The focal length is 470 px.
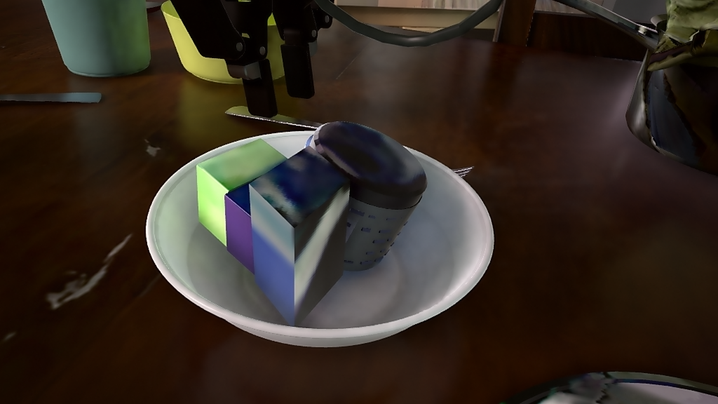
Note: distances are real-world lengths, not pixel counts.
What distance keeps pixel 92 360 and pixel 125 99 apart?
24.1 cm

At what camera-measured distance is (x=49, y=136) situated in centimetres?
29.8

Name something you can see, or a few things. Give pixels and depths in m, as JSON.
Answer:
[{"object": "blue rectangular block", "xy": [308, 224], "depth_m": 0.145}]

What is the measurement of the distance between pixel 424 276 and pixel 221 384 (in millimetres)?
94

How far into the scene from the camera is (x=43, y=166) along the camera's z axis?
26.9 centimetres

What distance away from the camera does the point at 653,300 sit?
216mm

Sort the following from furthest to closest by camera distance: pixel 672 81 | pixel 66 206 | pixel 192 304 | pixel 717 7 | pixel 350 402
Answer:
pixel 717 7
pixel 672 81
pixel 66 206
pixel 192 304
pixel 350 402

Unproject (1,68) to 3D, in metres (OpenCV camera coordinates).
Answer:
(-0.291, -0.108, 0.384)

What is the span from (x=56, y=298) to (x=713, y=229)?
33.3 centimetres

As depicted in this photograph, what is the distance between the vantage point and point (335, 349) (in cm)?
17.9

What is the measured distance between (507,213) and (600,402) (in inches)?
4.93

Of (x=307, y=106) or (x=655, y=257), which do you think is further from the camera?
(x=307, y=106)

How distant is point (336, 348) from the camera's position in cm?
18.0

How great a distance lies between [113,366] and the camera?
0.17 m

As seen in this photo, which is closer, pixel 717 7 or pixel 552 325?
pixel 552 325

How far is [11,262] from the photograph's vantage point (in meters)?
0.20

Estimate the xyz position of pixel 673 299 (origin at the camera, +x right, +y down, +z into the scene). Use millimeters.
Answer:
(145, 45, 218)

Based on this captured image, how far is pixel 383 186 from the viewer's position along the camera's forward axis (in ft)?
0.60
